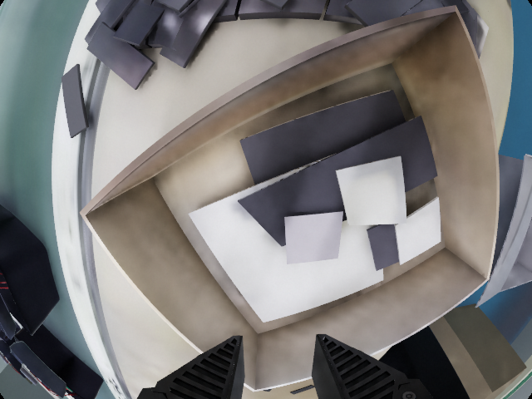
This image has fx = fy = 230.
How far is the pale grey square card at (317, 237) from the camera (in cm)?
15.9
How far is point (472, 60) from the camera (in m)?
0.056
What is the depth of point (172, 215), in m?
0.164
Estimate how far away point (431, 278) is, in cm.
14.4
